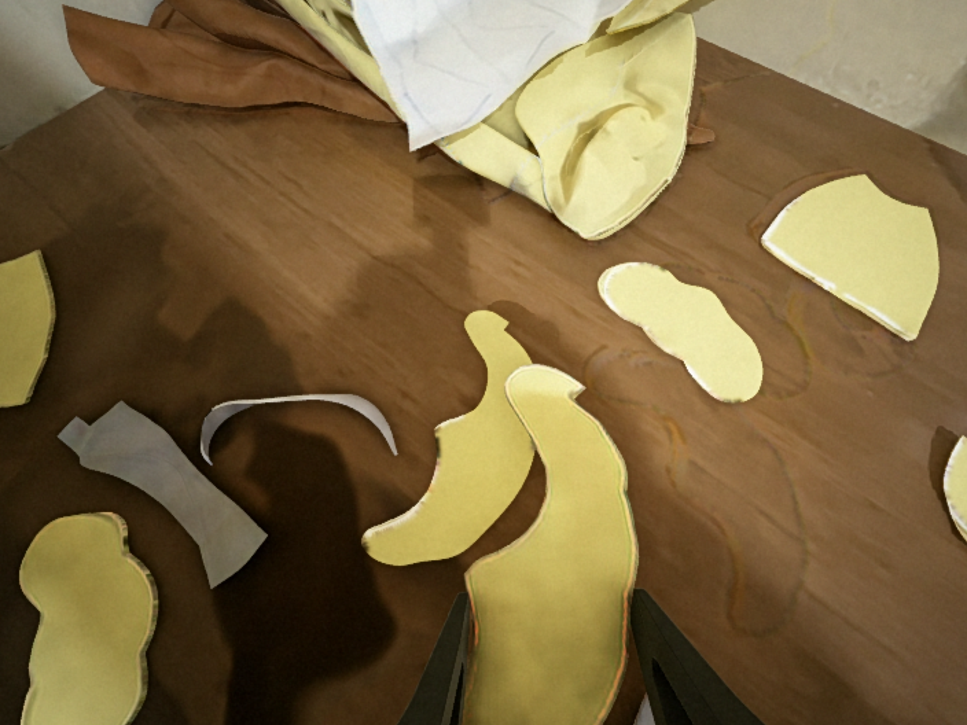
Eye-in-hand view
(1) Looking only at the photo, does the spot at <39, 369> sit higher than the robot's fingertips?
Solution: Yes.
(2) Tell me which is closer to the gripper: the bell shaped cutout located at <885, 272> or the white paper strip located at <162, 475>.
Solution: The white paper strip.
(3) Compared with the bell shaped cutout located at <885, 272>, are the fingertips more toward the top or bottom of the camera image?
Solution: Bottom.
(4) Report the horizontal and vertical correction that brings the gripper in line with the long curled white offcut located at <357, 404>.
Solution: 0.092 m left / 0.029 m up.
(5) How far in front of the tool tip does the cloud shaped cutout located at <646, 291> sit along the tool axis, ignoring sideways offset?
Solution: 0.120 m.
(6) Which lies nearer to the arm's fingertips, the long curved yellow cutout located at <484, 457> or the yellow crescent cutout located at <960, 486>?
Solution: The long curved yellow cutout.
